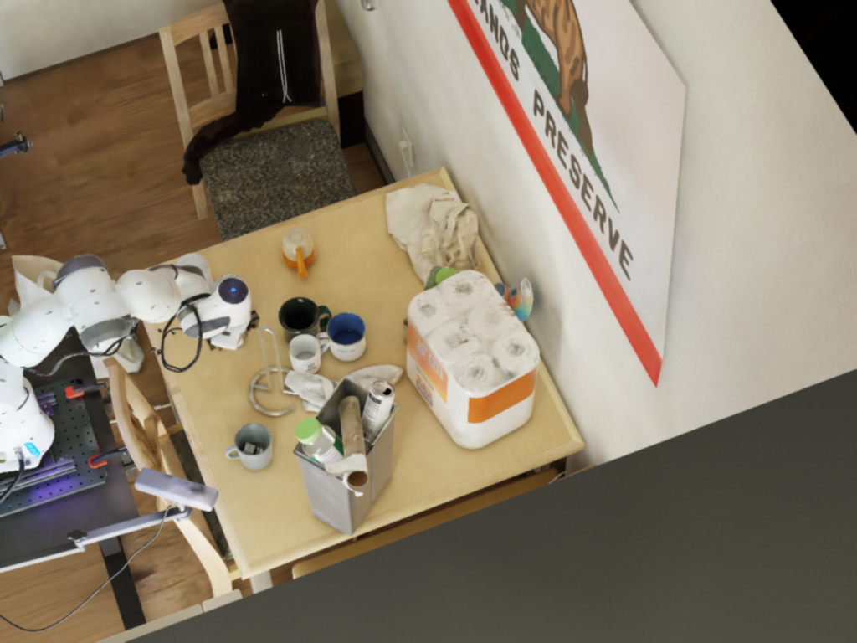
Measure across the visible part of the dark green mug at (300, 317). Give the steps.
Real size ≈ 13.5 cm
Opposite edges: (280, 324), (330, 309)
Apparent size = √((330 − 280)² + (324 − 309)²) = 52 px
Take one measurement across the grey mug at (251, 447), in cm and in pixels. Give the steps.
Real size ≈ 10.8 cm
Opposite edges: (243, 464), (263, 425)
Apparent size = √((263 − 243)² + (464 − 425)²) = 44 px
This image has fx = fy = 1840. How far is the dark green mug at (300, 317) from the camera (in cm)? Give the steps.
Distance from the camera = focal length × real size ÷ apparent size = 1840 × 13.5 ÷ 52 = 477.7 cm
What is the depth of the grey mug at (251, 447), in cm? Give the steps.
Distance from the camera = focal length × real size ÷ apparent size = 1840 × 10.8 ÷ 44 = 451.6 cm
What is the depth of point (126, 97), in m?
6.020
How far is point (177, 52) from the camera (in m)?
6.113
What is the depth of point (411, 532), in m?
4.472
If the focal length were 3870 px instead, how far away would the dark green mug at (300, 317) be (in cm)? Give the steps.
Distance from the camera = focal length × real size ÷ apparent size = 3870 × 13.5 ÷ 52 = 1004.7 cm
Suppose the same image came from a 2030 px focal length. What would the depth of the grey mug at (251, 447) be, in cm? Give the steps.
Distance from the camera = focal length × real size ÷ apparent size = 2030 × 10.8 ÷ 44 = 498.3 cm
